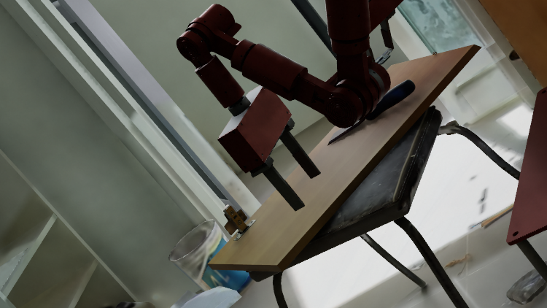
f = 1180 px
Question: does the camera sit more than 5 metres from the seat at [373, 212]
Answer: no

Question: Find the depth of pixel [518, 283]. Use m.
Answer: about 2.47 metres

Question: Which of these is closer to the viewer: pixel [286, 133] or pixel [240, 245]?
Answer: pixel [286, 133]

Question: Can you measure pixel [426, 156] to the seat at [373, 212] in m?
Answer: about 0.19 metres

